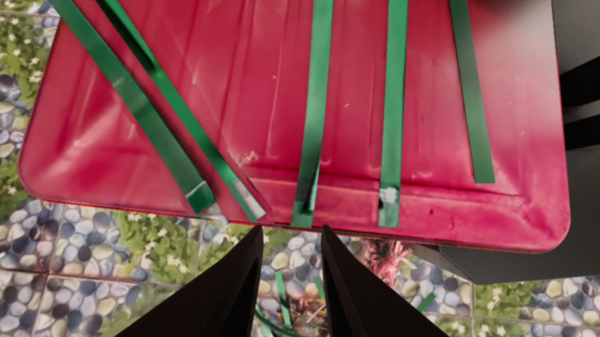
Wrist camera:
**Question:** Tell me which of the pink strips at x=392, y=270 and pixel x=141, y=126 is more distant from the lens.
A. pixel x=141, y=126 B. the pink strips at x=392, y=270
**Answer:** B

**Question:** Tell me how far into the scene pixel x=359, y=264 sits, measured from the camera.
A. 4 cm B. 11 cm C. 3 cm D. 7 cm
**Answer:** D

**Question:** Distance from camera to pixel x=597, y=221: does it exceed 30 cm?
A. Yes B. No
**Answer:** A

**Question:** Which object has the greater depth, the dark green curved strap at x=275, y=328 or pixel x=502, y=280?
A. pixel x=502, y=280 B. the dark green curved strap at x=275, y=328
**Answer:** B

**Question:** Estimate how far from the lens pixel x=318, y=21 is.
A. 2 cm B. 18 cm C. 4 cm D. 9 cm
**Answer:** B

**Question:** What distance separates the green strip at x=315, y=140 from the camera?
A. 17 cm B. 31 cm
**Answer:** A

